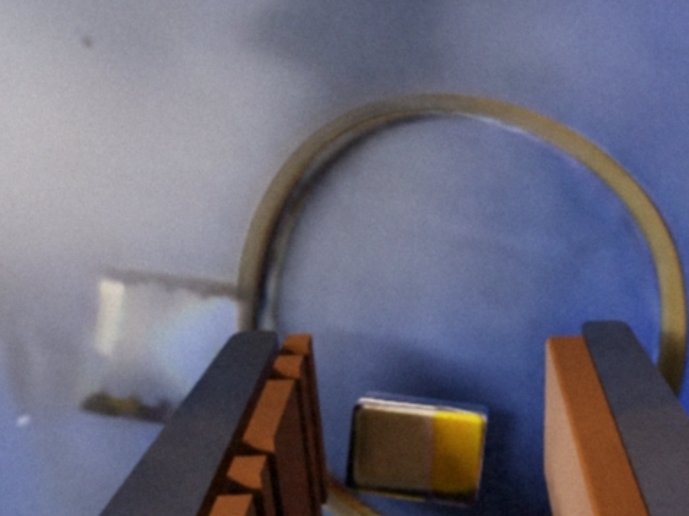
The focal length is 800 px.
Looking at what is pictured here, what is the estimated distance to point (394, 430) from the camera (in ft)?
0.244

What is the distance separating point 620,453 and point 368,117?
0.044 metres

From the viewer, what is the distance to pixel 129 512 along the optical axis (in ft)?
0.157

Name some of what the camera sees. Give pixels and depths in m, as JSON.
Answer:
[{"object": "rubber band", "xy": [595, 158], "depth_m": 0.075}, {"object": "small rectangular block", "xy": [424, 451], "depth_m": 0.074}]

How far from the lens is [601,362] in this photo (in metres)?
0.059

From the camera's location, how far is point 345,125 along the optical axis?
8.0 centimetres

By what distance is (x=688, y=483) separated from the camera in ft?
0.144

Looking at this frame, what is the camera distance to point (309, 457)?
0.065 metres

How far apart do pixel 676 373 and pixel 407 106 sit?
37 millimetres

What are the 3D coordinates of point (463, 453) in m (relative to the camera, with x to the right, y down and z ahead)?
(0.011, 0.018, 0.073)

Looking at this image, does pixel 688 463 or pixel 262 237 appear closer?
pixel 688 463

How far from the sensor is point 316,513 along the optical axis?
0.219ft

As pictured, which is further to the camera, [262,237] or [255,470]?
[262,237]

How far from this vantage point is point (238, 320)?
0.083m

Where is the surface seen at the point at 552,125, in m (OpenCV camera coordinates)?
(0.020, -0.013, 0.076)
